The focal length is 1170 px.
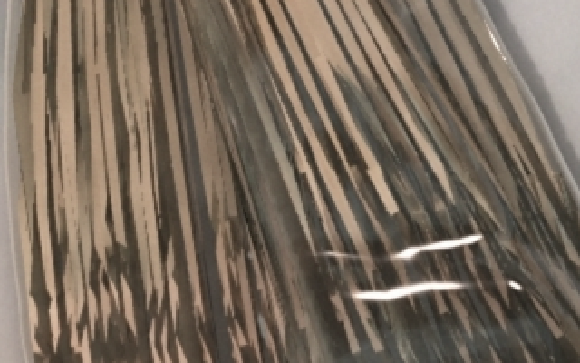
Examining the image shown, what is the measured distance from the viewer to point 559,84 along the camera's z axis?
1.055 feet

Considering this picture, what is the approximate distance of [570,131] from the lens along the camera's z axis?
32.2cm

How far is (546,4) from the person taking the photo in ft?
1.053

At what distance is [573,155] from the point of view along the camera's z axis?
322 mm

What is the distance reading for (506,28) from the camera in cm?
32.1
